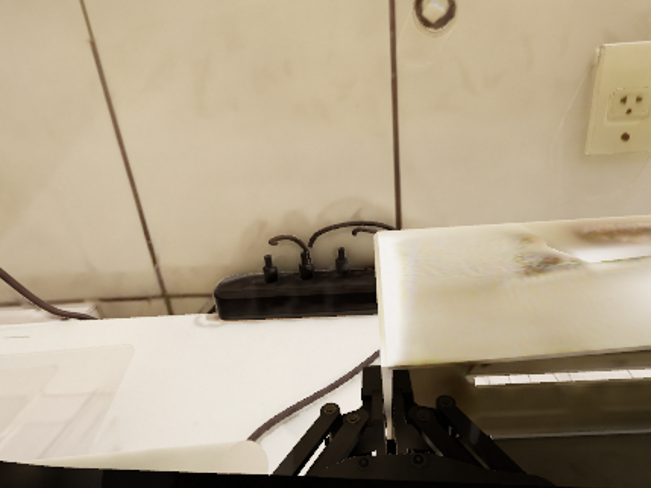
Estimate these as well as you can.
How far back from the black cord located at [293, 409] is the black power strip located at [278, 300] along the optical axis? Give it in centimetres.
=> 12.8cm.
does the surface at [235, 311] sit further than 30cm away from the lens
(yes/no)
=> Yes.
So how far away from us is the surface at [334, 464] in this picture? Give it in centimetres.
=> 11.8cm.
